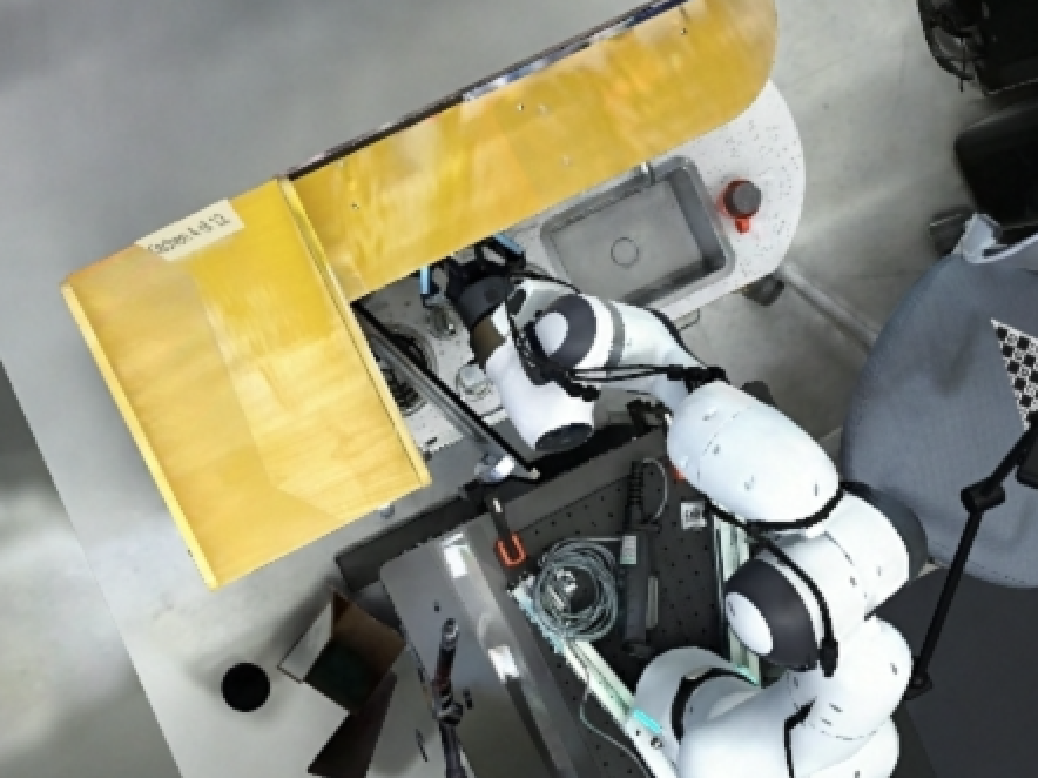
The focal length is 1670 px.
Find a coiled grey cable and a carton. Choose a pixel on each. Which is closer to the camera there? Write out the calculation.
Coiled grey cable: at (543, 579), depth ≈ 217.9 cm
Carton: at (344, 666), depth ≈ 278.3 cm
Comparison: 217.9 < 278.3
Closer to the camera: coiled grey cable
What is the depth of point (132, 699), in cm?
287.1
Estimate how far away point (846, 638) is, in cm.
163.0
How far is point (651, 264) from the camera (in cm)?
246.6
